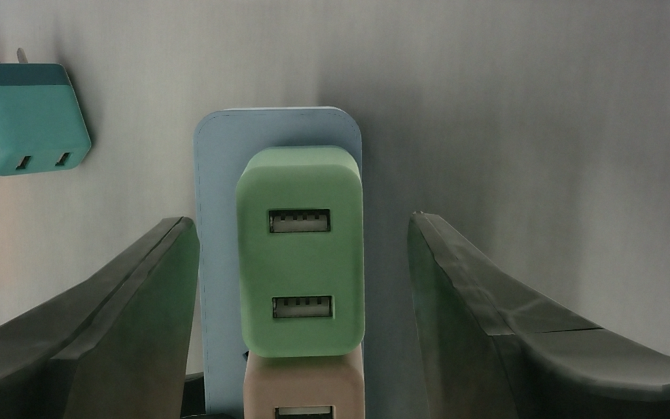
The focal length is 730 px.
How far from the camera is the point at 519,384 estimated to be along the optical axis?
7.8 cm

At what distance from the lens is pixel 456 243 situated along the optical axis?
12.4 cm

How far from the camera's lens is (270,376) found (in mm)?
152

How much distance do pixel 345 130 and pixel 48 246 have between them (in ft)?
0.86

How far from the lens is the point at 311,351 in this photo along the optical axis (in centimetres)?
15.1

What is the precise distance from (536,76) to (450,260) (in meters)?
0.07

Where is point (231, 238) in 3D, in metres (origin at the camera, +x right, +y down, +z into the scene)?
(-0.027, 0.008, 0.193)

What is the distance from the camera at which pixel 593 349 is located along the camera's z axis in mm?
79

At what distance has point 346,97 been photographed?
0.22m

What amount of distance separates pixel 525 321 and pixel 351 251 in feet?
0.20

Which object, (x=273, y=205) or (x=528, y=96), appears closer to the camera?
(x=273, y=205)

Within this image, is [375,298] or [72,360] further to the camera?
[375,298]

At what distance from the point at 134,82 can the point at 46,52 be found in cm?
8.8

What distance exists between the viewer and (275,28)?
0.778ft

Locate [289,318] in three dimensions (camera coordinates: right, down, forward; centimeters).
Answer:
(-0.9, 2.3, 15.1)

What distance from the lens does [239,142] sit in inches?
7.45

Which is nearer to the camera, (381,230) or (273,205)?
(273,205)
